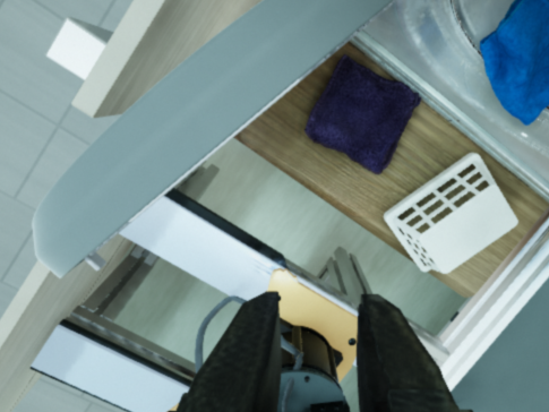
Input: How wide is the purple cloth at (371,134) where the fingers would close on it, in centimeters?
Output: approx. 10.8 cm
Input: What's the actual width of the white plastic basket, in centimeters?
Output: approx. 14.0 cm
Input: Which one is less deep in the scene, the blue cloth at (525,44) or the washing machine door?
Output: the washing machine door
